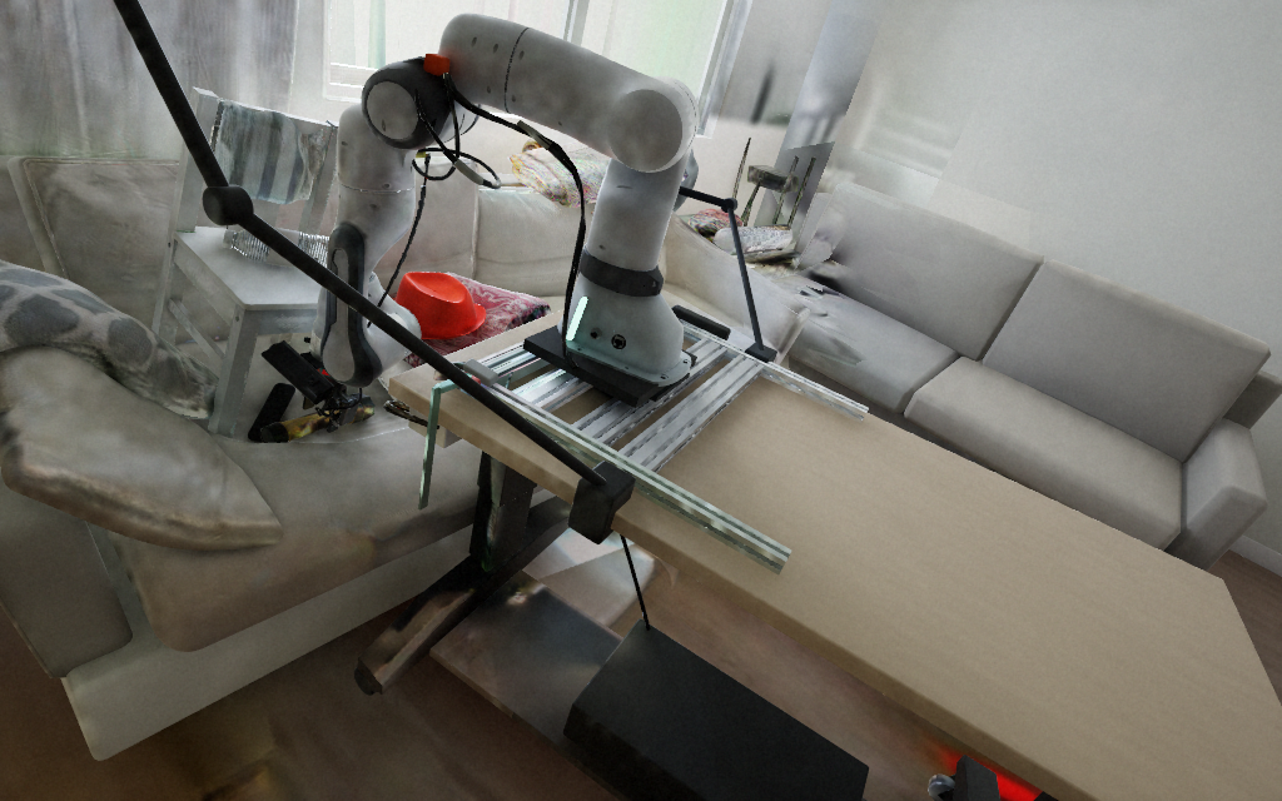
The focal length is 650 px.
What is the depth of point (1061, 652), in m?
0.756
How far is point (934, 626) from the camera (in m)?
0.739
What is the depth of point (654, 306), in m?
0.961
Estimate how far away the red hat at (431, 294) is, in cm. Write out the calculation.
Actual size ≈ 18.8 cm
Edge pixels: (415, 271), (461, 336)
Size in the image = √((461 - 415)² + (336 - 271)²) = 80 px
Depth = focal length × actual size / size in the image = 650 × 18.8 / 80 = 152.8 cm
